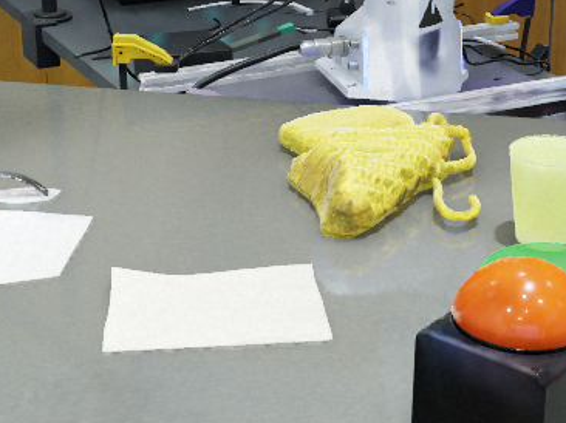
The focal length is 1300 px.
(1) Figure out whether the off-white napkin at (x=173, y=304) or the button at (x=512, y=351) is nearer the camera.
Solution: Closer: the button
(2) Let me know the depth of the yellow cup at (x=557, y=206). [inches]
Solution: Close to 42.8 inches.
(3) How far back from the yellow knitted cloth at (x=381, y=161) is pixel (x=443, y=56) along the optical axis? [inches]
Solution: 18.2 inches more distance.
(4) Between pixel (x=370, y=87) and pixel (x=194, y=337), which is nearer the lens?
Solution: I'd say pixel (x=194, y=337).
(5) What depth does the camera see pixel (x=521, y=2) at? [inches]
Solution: Around 77.7 inches.
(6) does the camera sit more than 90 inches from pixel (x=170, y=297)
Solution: no
